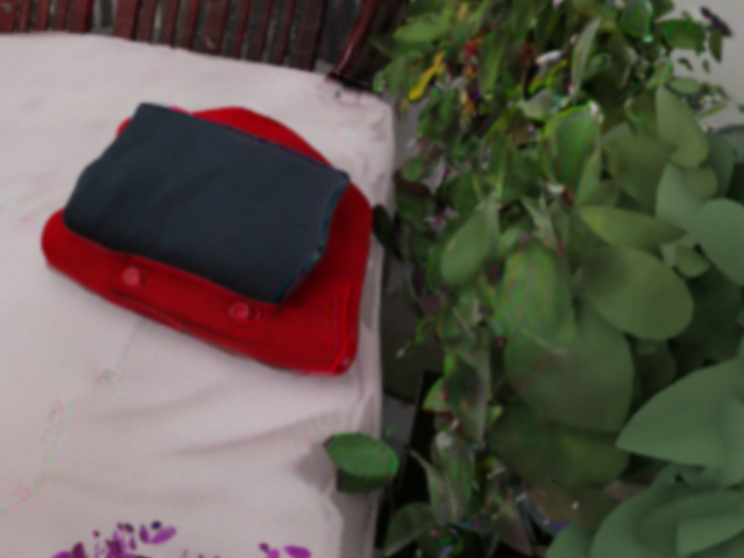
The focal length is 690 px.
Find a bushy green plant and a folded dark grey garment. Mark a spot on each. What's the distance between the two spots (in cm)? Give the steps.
Bushy green plant: at (635, 432), depth ≈ 37.4 cm
Folded dark grey garment: at (153, 187), depth ≈ 76.3 cm
Gap in the image plane ≈ 40.0 cm
Depth gap = 76.3 − 37.4 = 38.9 cm
Straight-line distance = √(gap in the image plane² + depth gap²) = √(40.0² + 38.9²) = 55.8 cm
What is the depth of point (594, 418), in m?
0.424
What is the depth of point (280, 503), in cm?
67.9
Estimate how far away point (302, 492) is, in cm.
68.8
